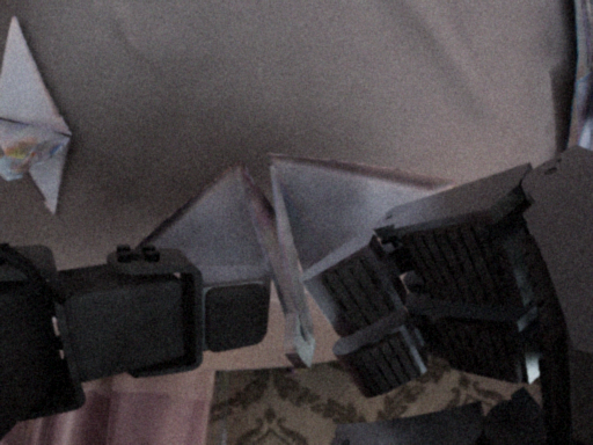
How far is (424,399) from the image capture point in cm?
40.6

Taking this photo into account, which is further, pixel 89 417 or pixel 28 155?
pixel 89 417

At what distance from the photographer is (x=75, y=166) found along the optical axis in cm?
14.4

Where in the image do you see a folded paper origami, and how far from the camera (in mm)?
(29, 153), 100 mm

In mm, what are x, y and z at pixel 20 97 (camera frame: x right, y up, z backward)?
(-161, 73, -104)

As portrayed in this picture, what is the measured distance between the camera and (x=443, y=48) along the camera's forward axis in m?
0.109

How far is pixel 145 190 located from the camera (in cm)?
16.1

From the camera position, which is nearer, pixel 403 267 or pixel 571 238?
pixel 571 238

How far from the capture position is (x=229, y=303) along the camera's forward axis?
0.239 feet

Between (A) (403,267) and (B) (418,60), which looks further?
(B) (418,60)

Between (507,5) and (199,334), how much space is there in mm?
190

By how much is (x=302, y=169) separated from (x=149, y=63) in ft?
0.306

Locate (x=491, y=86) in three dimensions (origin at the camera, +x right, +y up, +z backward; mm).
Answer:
(105, 73, -120)

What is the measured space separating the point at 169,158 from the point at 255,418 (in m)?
0.498

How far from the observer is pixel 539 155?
0.485 feet

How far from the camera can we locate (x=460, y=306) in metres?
0.071

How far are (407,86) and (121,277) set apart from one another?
5.49 inches

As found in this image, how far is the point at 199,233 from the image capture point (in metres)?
0.109
